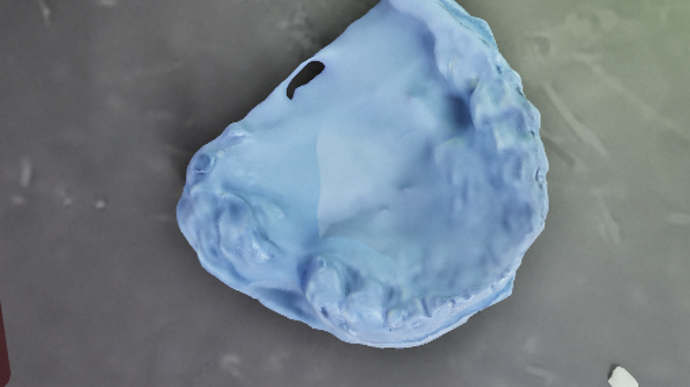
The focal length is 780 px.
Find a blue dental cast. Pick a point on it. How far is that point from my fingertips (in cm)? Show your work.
Where the fingertips would meet: at (397, 286), depth ≈ 7.7 cm
Blue dental cast: at (394, 156), depth ≈ 15.9 cm
Forward = object depth - fingertip depth = 15.9 - 7.7 = 8.2 cm
Right of the fingertips ≈ 0.0 cm
Down from the fingertips ≈ -1.4 cm
Distance = sqrt(forward^2 + right^2 + down^2) = sqrt(8.2^2 + 0.0^2 + (-1.4)^2) = 8.3 cm
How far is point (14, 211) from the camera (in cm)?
16.8
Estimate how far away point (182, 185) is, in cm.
16.8
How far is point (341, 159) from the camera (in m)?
0.15
